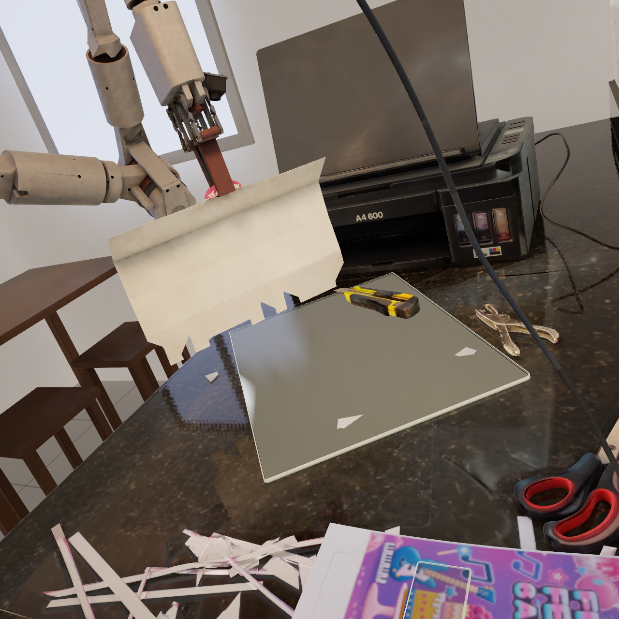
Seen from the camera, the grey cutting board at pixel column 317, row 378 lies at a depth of 68.9 cm.
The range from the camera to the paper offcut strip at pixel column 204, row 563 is 46.1 cm.
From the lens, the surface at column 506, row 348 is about 62.1 cm away.
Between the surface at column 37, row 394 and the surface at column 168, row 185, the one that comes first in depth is the surface at column 168, row 185.
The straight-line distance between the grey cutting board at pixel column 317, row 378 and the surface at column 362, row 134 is 44.7 cm.
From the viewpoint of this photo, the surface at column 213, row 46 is 187.7 cm away.
